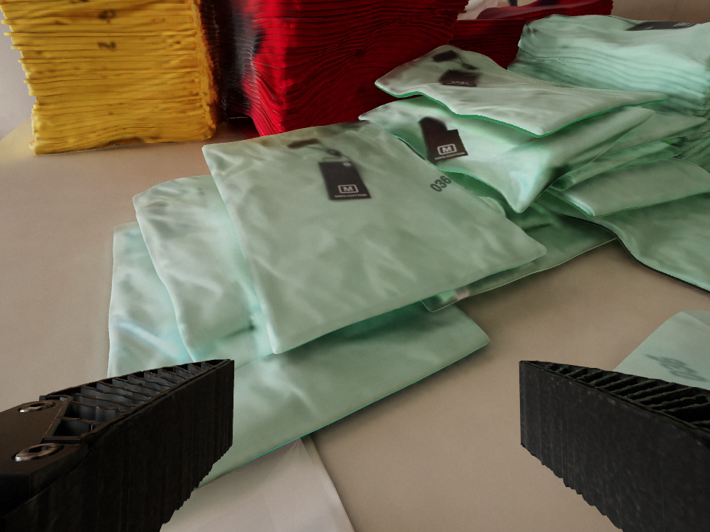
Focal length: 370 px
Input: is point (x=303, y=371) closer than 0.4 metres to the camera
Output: Yep
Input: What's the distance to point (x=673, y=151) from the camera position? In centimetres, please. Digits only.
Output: 52.9
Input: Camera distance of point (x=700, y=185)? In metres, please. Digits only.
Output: 0.494
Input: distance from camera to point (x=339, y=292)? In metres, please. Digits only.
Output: 0.302
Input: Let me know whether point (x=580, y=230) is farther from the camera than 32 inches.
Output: Nope
